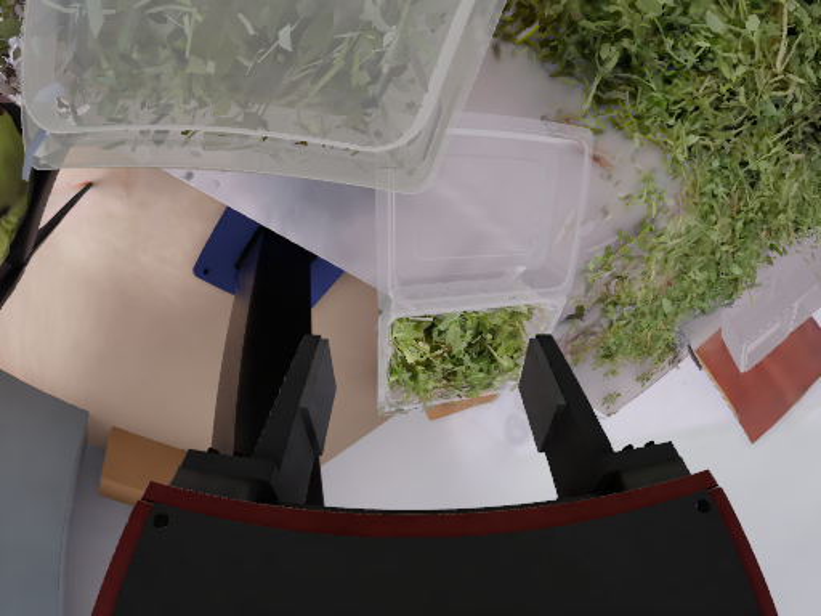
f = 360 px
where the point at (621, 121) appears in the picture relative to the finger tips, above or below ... above
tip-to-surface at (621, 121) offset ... 13.3 cm right, then 10.0 cm up, then 11.9 cm forward
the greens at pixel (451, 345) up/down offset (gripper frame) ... 5.4 cm down
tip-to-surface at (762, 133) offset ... 29.4 cm right, then 12.7 cm up, then 12.2 cm forward
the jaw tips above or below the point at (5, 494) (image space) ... above
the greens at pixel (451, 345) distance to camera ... 24.3 cm
